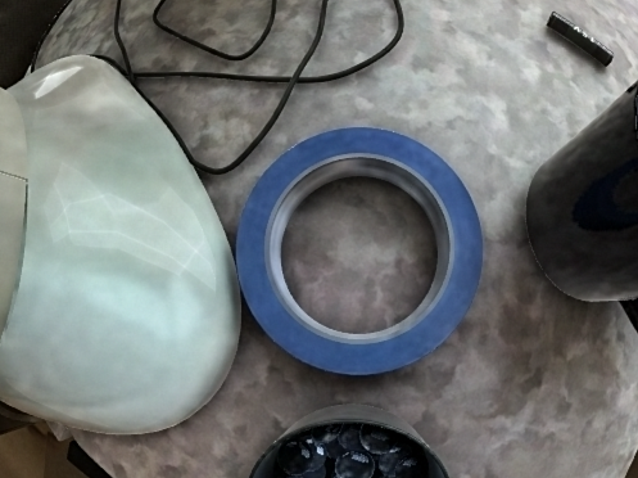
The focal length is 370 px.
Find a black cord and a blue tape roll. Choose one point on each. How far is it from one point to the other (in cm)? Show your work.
Black cord: at (297, 72), depth ≈ 17.9 cm
Blue tape roll: at (456, 289), depth ≈ 14.2 cm
Offset in the image plane ≈ 13.3 cm
Depth offset = 17.9 - 14.2 = 3.7 cm
Straight-line distance = √(offset in the image plane² + depth offset²) = √(13.3² + 3.7²) = 13.8 cm
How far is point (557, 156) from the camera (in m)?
0.133
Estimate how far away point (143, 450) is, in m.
0.184
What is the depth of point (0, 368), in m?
0.128
